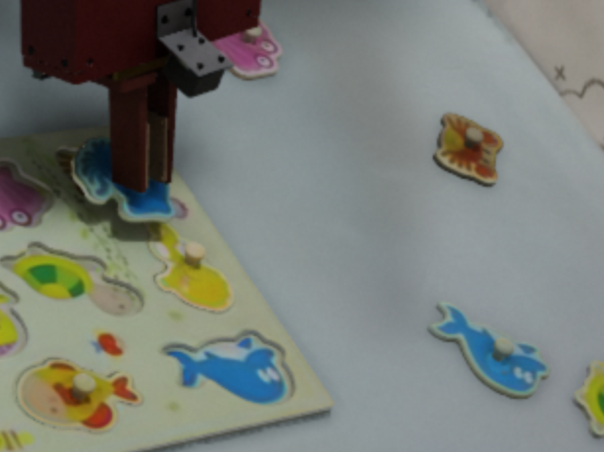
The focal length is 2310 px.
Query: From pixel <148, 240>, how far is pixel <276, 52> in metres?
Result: about 0.23m
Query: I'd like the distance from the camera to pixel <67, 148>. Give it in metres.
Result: about 1.33m
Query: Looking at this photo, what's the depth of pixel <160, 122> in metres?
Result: about 1.27m
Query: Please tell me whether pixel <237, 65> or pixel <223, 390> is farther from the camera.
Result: pixel <237, 65>
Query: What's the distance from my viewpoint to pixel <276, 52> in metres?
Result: about 1.48m
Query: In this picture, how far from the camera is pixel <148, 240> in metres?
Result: about 1.30m
